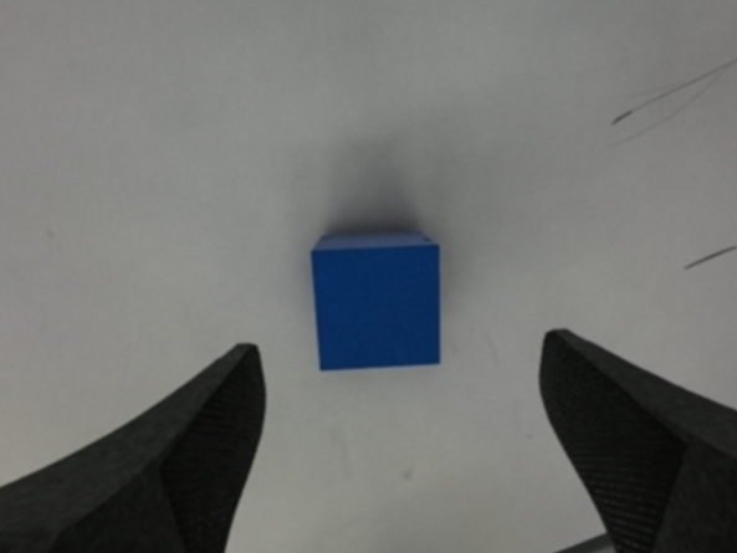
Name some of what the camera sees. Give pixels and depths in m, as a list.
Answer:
- blue cube (364, 316): 0.166 m

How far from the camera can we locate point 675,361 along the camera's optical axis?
0.227 m

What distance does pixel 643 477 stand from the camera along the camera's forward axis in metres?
0.073

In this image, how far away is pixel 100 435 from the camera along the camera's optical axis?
0.227 metres

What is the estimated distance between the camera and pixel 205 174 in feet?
0.658

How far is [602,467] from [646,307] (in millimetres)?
166

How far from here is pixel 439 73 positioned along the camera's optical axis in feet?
0.636

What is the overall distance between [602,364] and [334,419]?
0.549ft

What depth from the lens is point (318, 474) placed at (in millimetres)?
236

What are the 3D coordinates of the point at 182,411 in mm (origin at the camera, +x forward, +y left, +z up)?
(78, 34, -25)

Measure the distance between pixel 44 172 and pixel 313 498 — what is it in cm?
21.3

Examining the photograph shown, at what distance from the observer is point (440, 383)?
226mm

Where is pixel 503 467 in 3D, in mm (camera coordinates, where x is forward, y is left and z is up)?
(238, -77, -109)

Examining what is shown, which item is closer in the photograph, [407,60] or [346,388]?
[407,60]

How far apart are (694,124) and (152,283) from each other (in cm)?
27.3

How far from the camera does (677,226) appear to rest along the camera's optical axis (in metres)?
0.211

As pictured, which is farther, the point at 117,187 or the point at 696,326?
the point at 696,326
